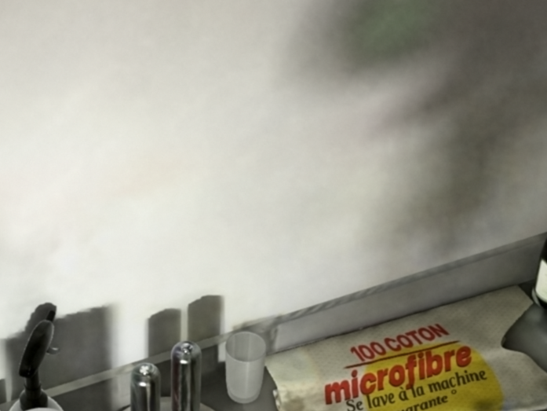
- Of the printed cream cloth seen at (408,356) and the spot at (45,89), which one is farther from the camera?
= printed cream cloth seen at (408,356)
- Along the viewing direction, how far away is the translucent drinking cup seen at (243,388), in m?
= 3.25
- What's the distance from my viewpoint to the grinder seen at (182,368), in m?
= 3.07
